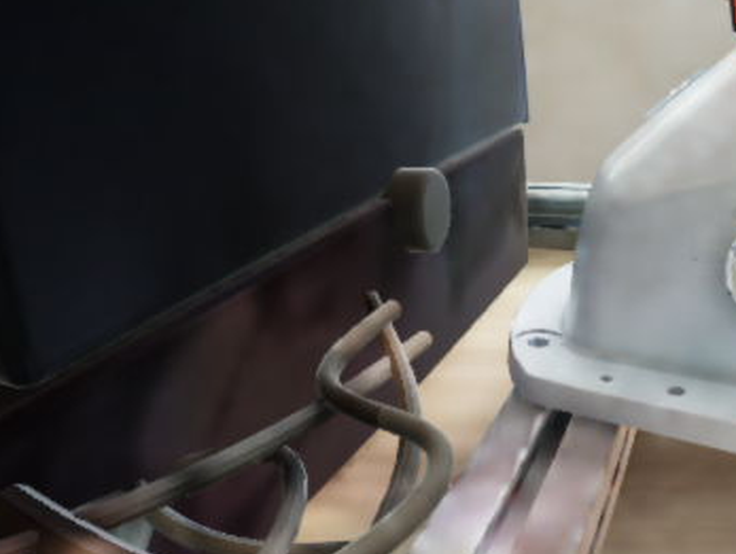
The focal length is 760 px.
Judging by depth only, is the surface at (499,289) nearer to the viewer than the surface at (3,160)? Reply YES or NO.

NO

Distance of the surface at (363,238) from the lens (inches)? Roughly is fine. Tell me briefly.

The camera is 11 inches from the surface at (363,238).

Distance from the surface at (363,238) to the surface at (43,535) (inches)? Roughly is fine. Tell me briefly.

They're about 7 inches apart.

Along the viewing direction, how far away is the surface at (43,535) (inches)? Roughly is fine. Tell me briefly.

Approximately 5 inches.

